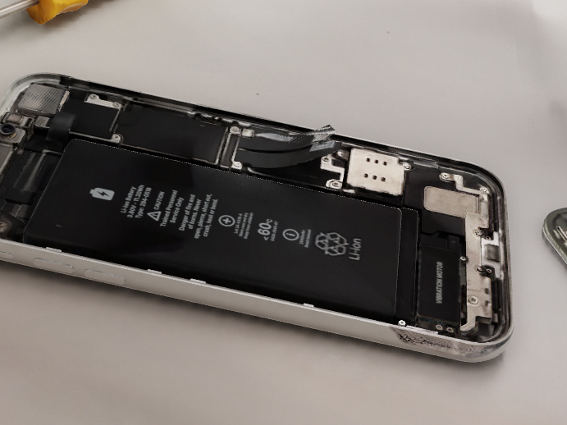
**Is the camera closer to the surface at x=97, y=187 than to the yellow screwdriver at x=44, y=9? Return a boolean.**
True

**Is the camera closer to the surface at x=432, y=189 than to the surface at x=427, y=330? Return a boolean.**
False

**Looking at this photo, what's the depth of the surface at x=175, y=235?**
Roughly 25.1 cm.

